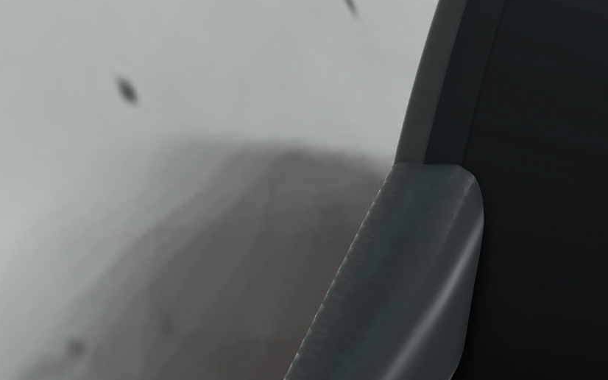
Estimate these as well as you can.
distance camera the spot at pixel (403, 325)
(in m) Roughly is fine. About 0.10 m from the camera.
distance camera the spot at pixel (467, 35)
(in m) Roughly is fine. About 0.11 m from the camera.
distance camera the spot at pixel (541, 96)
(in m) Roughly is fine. About 0.11 m from the camera.
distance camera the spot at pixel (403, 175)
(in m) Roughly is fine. About 0.11 m from the camera.
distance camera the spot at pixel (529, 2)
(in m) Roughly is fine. About 0.11 m from the camera.
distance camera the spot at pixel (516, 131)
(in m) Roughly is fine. About 0.11 m from the camera.
